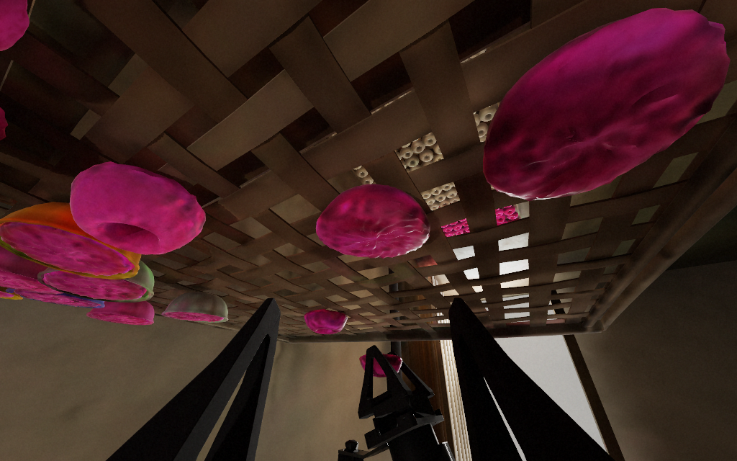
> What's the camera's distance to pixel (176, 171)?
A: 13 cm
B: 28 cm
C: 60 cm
A: 13 cm
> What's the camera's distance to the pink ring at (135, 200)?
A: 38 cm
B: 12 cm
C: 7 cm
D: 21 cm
B: 12 cm
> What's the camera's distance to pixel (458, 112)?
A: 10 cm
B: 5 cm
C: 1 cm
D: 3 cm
A: 10 cm
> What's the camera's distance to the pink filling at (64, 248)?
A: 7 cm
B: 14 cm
B: 14 cm
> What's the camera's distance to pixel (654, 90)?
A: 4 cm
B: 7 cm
B: 7 cm
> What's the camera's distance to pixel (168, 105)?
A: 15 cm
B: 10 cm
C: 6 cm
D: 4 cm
B: 10 cm
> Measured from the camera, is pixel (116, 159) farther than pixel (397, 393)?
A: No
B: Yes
A: No
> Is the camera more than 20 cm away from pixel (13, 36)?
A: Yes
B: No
B: No
